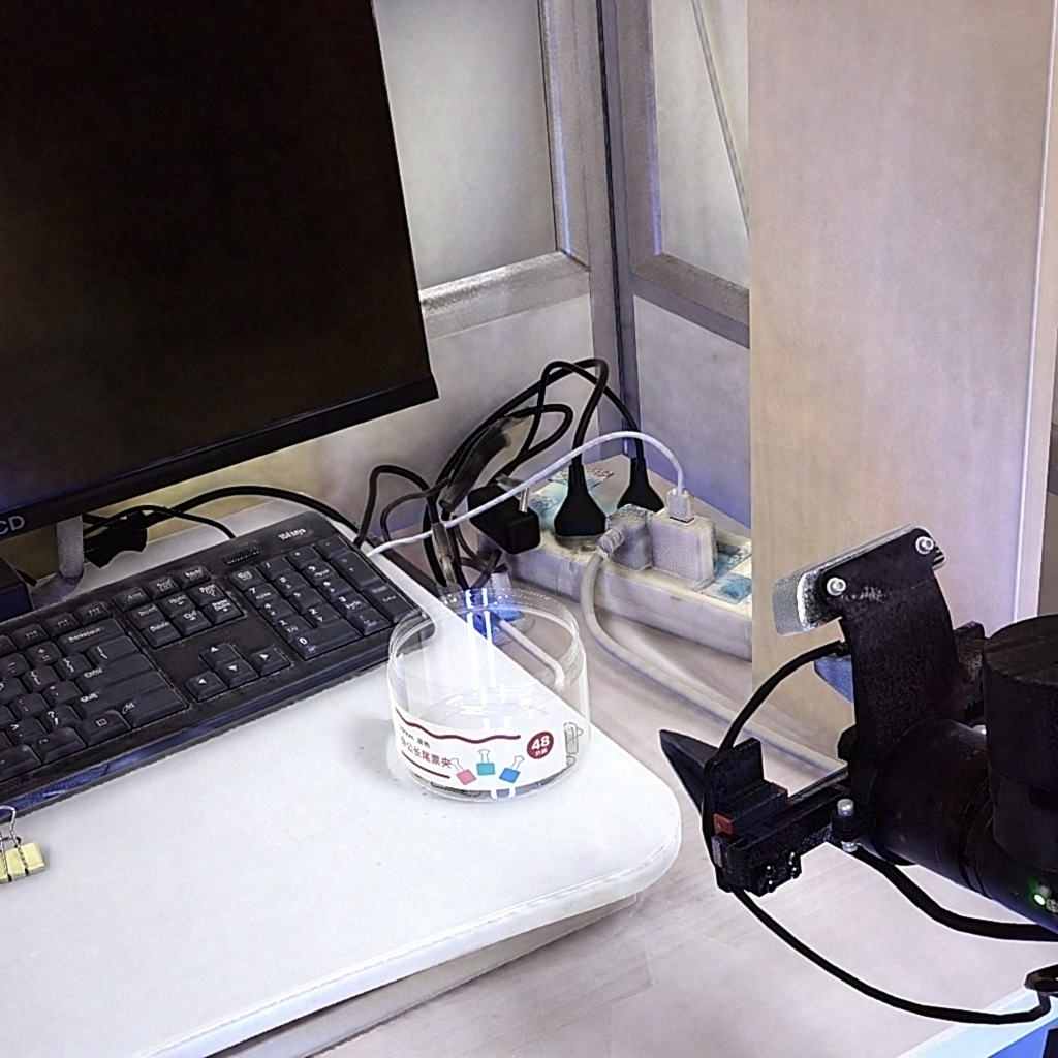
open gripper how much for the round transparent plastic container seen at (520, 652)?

10.0 centimetres.

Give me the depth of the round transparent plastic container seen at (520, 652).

106.6 centimetres.

